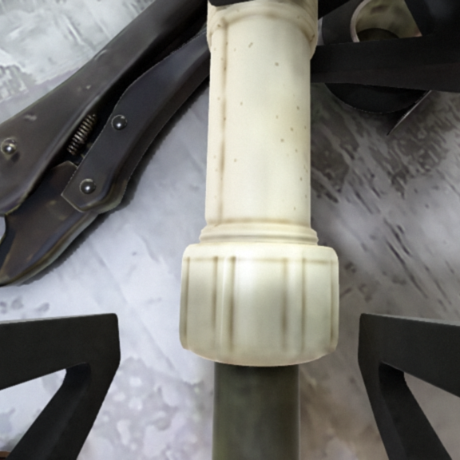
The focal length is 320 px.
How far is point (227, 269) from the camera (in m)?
0.065
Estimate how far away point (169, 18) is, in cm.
14.5
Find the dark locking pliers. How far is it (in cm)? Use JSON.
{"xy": [160, 61], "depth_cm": 14.3}
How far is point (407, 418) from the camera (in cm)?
6.4
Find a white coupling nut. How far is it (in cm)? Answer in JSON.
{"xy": [282, 303], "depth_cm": 6.4}
